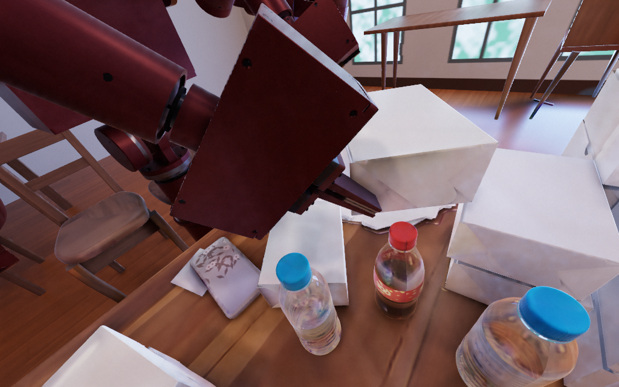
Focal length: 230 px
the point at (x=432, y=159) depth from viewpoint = 19.4 cm
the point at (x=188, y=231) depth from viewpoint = 68.1 cm
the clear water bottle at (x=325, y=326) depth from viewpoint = 25.1 cm
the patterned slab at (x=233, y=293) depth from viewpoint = 38.1 cm
